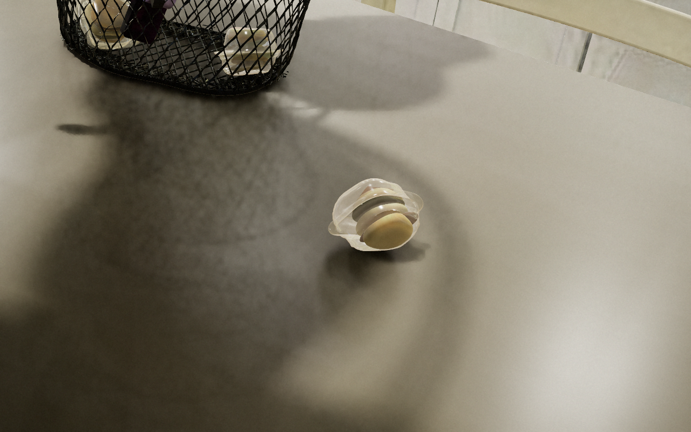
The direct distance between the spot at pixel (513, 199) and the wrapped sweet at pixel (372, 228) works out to 13.2 cm.
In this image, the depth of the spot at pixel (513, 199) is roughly 60.1 cm.
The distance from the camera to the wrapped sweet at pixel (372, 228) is 50.2 cm.
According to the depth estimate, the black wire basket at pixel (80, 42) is 68.7 cm from the camera.
